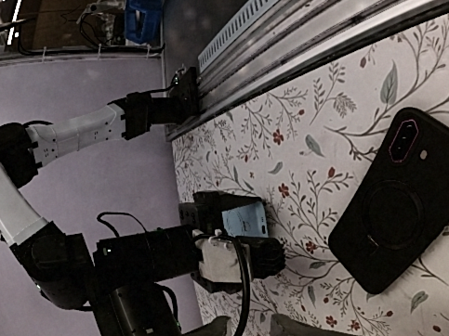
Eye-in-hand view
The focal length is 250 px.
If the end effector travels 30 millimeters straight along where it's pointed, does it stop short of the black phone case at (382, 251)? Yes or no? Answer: Yes
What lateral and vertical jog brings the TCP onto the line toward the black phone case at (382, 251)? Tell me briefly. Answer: 108 millimeters to the right and 11 millimeters up, roughly.
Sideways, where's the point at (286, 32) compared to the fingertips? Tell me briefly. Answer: About 50 millimeters to the right.
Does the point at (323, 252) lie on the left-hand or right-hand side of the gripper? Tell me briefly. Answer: Should be right.
